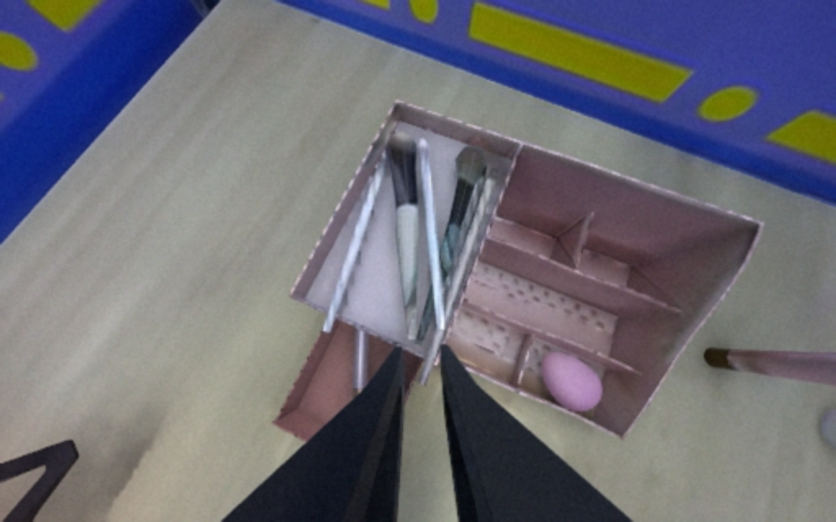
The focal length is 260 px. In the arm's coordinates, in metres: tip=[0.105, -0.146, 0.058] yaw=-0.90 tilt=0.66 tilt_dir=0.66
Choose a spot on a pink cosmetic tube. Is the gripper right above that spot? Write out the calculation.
Pink cosmetic tube: pixel (795, 366)
Spot straight below the gripper: (423, 346)
Gap right in the image ≈ 0.268 m
Gap up in the image ≈ -0.028 m
Image right, in the arm's axes = (cos(yaw), sin(yaw)) = (cos(-0.90), sin(-0.90)) = (0.622, -0.783)
Image up, in the arm's axes = (-sin(yaw), cos(yaw)) = (0.783, 0.622)
Move = gap right · image right + gap up · image up = 0.268 · (0.622, -0.783) + (-0.028) · (0.783, 0.622) = (0.145, -0.227) m
Target = tip + move = (0.105, -0.146) + (0.145, -0.227) = (0.250, -0.373) m
Length of the move = √(0.145² + (-0.227)²) = 0.269 m
Lined up (within 0.02 m)? 0.269 ≥ 0.02, so no
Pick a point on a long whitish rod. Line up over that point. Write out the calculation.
Long whitish rod: pixel (431, 238)
Spot straight below the gripper: (423, 346)
Gap right in the image ≈ 0.009 m
Gap up in the image ≈ 0.068 m
Image right, in the arm's axes = (cos(yaw), sin(yaw)) = (cos(-0.90), sin(-0.90)) = (0.622, -0.783)
Image up, in the arm's axes = (-sin(yaw), cos(yaw)) = (0.783, 0.622)
Move = gap right · image right + gap up · image up = 0.009 · (0.622, -0.783) + 0.068 · (0.783, 0.622) = (0.059, 0.035) m
Target = tip + move = (0.105, -0.146) + (0.059, 0.035) = (0.164, -0.111) m
Length of the move = √(0.059² + 0.035²) = 0.069 m
Lined up already (within 0.02 m)? 0.069 ≥ 0.02, so no
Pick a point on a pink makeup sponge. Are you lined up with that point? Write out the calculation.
Pink makeup sponge: pixel (582, 387)
Spot straight below the gripper: (423, 346)
Gap right in the image ≈ 0.126 m
Gap up in the image ≈ -0.040 m
Image right, in the arm's axes = (cos(yaw), sin(yaw)) = (cos(-0.90), sin(-0.90)) = (0.622, -0.783)
Image up, in the arm's axes = (-sin(yaw), cos(yaw)) = (0.783, 0.622)
Move = gap right · image right + gap up · image up = 0.126 · (0.622, -0.783) + (-0.040) · (0.783, 0.622) = (0.047, -0.124) m
Target = tip + move = (0.105, -0.146) + (0.047, -0.124) = (0.152, -0.270) m
Length of the move = √(0.047² + (-0.124)²) = 0.133 m
Lined up (within 0.02 m)? 0.133 ≥ 0.02, so no
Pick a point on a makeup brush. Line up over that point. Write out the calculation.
Makeup brush: pixel (404, 145)
Spot straight below the gripper: (423, 346)
Gap right in the image ≈ -0.006 m
Gap up in the image ≈ 0.137 m
Image right, in the arm's axes = (cos(yaw), sin(yaw)) = (cos(-0.90), sin(-0.90)) = (0.622, -0.783)
Image up, in the arm's axes = (-sin(yaw), cos(yaw)) = (0.783, 0.622)
Move = gap right · image right + gap up · image up = -0.006 · (0.622, -0.783) + 0.137 · (0.783, 0.622) = (0.104, 0.090) m
Target = tip + move = (0.105, -0.146) + (0.104, 0.090) = (0.209, -0.056) m
Length of the move = √(0.104² + 0.090²) = 0.138 m
Lined up already (within 0.02 m)? 0.138 ≥ 0.02, so no
